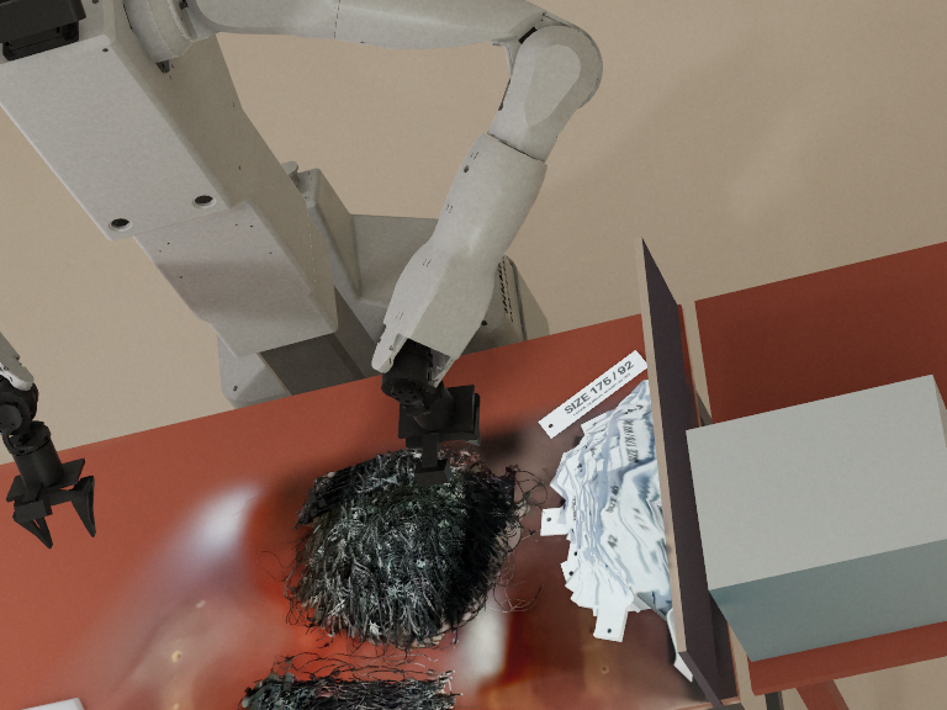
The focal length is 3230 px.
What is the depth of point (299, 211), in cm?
464.6
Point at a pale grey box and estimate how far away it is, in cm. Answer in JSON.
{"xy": [795, 576], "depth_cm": 405.2}
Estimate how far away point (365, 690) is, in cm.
441.5
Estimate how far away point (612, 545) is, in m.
4.35
